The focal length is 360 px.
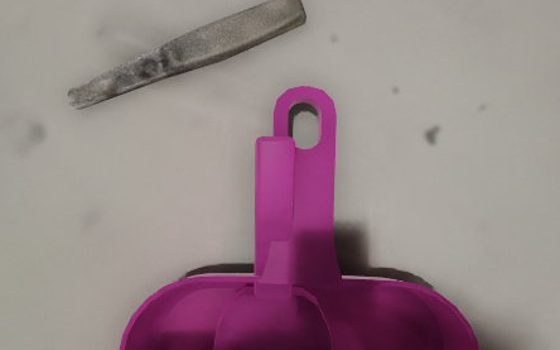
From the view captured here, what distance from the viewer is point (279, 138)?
0.402ft

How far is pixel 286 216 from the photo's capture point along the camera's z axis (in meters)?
0.12

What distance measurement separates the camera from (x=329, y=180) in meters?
0.13

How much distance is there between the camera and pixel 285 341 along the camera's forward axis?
12.9 cm

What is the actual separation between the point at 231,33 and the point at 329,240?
93 millimetres

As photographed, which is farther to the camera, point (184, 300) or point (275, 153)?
point (184, 300)

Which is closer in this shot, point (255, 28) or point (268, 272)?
point (268, 272)

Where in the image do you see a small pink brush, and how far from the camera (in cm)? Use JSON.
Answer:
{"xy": [259, 348], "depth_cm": 12.9}

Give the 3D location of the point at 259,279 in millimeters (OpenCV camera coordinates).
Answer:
(-7, 36, 124)

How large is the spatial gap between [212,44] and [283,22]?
3.1 centimetres

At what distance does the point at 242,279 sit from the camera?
0.407 ft

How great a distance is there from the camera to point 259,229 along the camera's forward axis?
125 mm

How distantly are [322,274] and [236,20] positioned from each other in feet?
0.35

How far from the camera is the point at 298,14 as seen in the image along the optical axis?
0.15 meters

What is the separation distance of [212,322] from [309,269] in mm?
49

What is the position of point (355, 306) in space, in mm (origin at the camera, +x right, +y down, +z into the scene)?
(30, 53, 146)

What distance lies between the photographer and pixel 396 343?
14.6 cm
